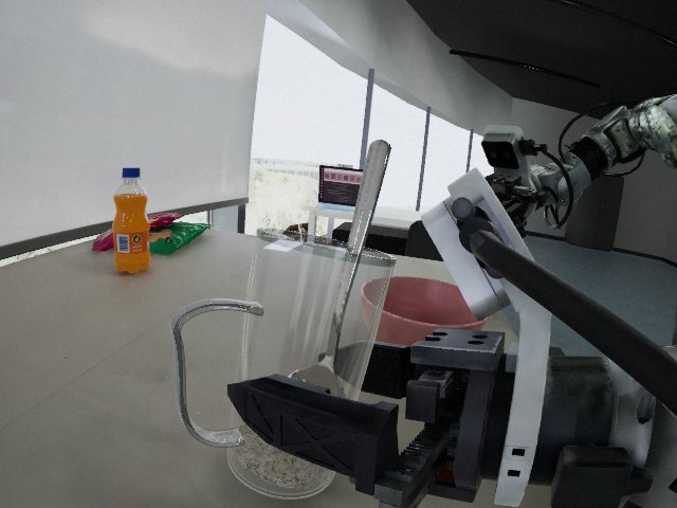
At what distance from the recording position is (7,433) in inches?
5.48

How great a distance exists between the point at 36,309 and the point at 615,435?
501 millimetres

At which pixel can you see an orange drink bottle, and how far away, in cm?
(130, 231), 44.6 cm

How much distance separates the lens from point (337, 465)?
9.4 centimetres

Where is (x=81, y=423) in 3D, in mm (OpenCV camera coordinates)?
(-178, 118, 177)

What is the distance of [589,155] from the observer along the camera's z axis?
384mm

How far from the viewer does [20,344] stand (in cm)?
23.6

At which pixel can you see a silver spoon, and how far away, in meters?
[376,150], 0.179 meters

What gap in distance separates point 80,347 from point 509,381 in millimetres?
345

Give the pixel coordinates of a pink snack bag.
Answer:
[162,217]

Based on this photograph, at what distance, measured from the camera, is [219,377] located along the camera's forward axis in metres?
0.268

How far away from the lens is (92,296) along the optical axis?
1.212 feet

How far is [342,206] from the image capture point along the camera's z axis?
2.047 metres

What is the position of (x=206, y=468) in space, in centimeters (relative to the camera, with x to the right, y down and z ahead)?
(-7.9, 12.9, 17.3)

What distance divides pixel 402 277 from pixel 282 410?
1.014 feet

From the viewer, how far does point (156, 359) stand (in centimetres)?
27.5

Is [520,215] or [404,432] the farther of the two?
[520,215]

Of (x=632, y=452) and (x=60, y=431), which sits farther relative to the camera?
(x=60, y=431)

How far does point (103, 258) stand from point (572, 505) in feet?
2.155

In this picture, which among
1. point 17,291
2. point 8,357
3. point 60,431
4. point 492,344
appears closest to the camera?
point 492,344

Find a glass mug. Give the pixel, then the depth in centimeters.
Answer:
[327,296], 12.9 centimeters
